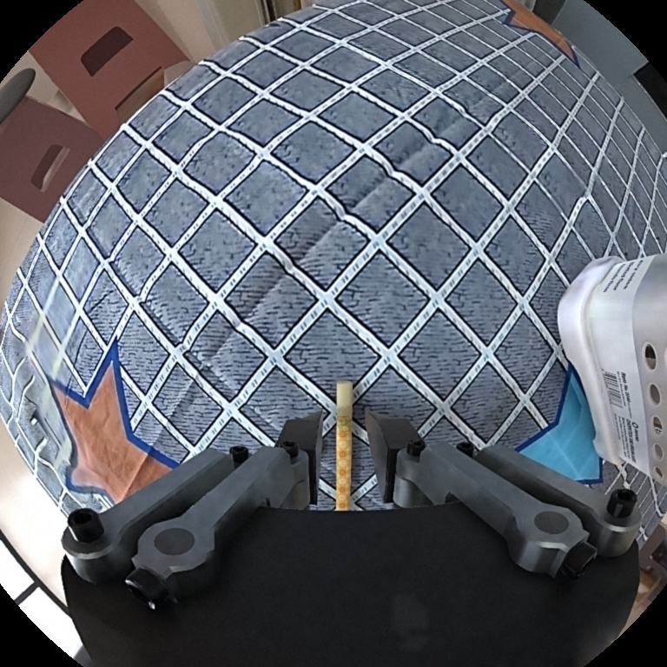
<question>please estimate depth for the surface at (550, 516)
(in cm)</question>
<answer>2.8</answer>
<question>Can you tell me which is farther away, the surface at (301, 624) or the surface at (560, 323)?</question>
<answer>surface at (560, 323)</answer>
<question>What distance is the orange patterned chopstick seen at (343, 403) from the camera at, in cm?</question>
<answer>14.2</answer>
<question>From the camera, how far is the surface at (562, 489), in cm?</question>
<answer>3.3</answer>
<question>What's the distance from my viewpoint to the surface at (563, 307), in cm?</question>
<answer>14.2</answer>
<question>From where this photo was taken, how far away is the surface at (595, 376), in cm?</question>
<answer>12.7</answer>
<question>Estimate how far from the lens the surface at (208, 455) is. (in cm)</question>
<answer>5.3</answer>
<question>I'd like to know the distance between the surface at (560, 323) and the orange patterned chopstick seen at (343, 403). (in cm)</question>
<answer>14.7</answer>
